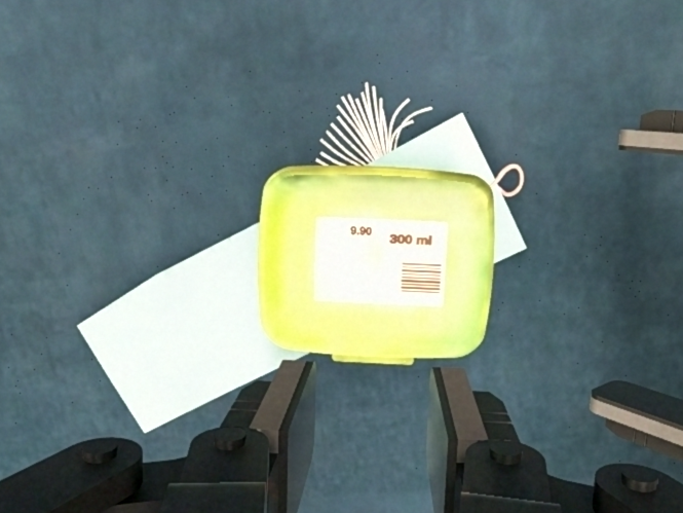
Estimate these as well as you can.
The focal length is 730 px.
> Need depth of the green box seen at (404,254) from the camera. Answer in mm. Digits only.
274
> What's the camera depth reading for the spot at (654,332) (mm)? Digits only.
347
> What's the z-distance of the spot at (42,309) from the camera (mm)? Digits only.
364
> Say how far the green box seen at (404,254) is from the spot at (654,332). Answer in mm. Digits only.
150
